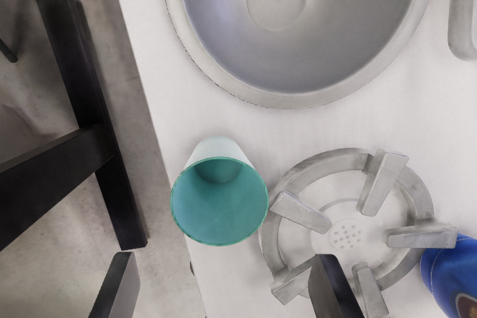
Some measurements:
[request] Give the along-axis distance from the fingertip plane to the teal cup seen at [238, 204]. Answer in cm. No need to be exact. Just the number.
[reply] 5
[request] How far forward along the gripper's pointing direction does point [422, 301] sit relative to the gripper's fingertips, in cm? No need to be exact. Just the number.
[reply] 7
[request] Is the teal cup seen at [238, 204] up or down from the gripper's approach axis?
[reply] down
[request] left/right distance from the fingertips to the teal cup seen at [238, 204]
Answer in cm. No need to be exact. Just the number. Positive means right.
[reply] 1
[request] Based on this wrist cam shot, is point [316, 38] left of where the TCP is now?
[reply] No.
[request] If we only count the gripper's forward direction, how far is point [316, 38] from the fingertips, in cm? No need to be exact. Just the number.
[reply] 16
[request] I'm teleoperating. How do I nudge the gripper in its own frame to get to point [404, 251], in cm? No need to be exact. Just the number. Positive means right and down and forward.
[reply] [15, 8, 7]
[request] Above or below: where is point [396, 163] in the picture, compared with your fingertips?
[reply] Above.
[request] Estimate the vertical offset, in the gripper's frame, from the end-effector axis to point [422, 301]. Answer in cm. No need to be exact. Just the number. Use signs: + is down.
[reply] 14
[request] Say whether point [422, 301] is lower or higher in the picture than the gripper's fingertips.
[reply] Lower.
